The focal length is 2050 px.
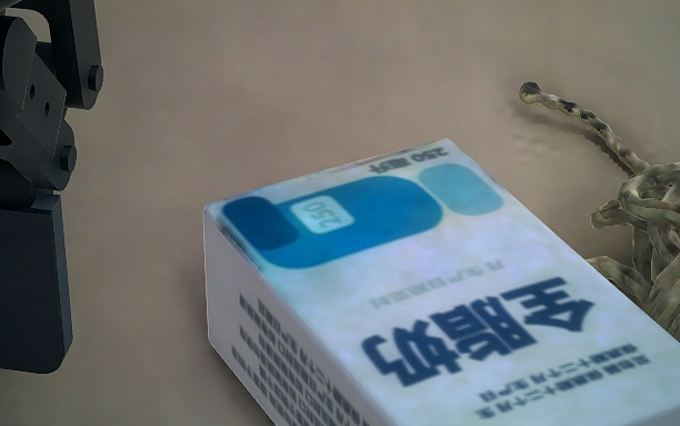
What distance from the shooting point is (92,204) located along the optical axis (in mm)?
517

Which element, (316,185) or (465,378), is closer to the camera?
(465,378)

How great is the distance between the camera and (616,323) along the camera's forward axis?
412 mm

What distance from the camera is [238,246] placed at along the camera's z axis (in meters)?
0.435

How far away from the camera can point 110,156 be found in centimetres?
53.6

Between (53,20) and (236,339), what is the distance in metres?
0.108

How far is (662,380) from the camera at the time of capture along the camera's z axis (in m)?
0.397

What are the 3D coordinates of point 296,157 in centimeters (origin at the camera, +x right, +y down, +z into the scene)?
(-1.2, -1.5, 53.7)

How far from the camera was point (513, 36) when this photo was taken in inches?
23.38

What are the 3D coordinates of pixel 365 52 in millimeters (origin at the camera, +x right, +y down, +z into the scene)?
(7, -46, 584)

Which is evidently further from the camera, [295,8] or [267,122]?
[295,8]

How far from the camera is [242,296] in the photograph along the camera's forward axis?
0.438m

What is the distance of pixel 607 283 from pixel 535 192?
0.102 metres

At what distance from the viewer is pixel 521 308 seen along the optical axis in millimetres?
414

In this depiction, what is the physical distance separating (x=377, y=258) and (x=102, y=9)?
0.204 m

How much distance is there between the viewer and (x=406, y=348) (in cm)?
40.3

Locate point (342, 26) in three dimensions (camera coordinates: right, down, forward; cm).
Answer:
(0.1, -5.4, 59.8)

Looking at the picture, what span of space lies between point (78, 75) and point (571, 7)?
0.266 metres

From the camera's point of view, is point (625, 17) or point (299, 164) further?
point (625, 17)

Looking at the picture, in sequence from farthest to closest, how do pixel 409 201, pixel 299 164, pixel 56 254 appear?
pixel 299 164 > pixel 409 201 > pixel 56 254

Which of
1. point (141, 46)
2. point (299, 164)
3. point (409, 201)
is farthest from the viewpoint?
point (141, 46)

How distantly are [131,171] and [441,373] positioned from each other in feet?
0.518

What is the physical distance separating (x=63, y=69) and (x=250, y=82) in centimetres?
19.9
